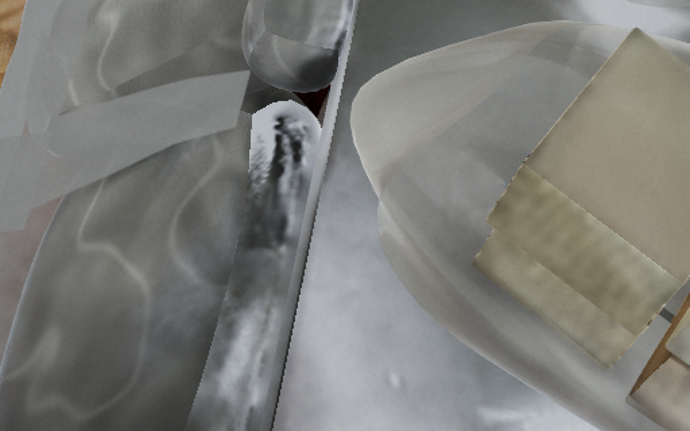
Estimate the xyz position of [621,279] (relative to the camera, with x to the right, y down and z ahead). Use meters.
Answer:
(0.102, 0.024, 0.655)

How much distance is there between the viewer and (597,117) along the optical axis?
2.161 ft

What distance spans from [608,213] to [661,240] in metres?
0.02

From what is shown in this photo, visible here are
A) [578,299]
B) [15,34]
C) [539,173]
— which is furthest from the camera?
[15,34]

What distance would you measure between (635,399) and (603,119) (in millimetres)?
122

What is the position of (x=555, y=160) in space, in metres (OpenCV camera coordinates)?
(0.076, -0.020, 0.646)

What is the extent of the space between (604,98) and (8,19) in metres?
0.98

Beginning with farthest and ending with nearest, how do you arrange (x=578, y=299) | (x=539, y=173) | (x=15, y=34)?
1. (x=15, y=34)
2. (x=578, y=299)
3. (x=539, y=173)

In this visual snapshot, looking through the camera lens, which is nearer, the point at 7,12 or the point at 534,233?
the point at 534,233

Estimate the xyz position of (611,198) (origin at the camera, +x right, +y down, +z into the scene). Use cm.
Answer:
(9.6, -0.6, 64.4)

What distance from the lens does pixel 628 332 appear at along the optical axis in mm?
689

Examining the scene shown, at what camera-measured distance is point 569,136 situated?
25.67 inches

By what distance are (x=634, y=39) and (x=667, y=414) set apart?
14.9cm

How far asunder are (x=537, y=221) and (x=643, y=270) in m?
0.04

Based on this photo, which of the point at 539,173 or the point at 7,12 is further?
the point at 7,12

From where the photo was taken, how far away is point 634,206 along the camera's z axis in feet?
2.11

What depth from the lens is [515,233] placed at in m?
0.68

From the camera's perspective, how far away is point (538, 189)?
25.49 inches

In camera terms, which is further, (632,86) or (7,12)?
(7,12)

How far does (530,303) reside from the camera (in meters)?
0.72

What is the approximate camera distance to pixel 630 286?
0.66 meters

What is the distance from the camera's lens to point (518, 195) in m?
0.66

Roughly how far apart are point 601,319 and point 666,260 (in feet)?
0.21
